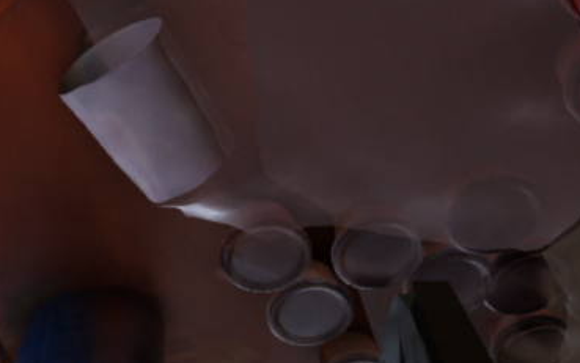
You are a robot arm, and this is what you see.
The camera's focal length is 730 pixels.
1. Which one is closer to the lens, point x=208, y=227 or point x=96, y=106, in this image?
Point x=96, y=106.
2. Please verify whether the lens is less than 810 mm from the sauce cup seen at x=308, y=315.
Yes.
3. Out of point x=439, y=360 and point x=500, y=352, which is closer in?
Point x=439, y=360.
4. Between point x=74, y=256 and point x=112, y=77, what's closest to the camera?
Point x=112, y=77.
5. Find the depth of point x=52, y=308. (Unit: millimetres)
350 mm.
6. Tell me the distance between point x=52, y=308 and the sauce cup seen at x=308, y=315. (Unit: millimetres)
126 mm.
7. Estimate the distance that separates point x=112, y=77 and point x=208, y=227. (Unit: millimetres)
112 mm.
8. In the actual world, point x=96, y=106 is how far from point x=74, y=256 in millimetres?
111 mm.
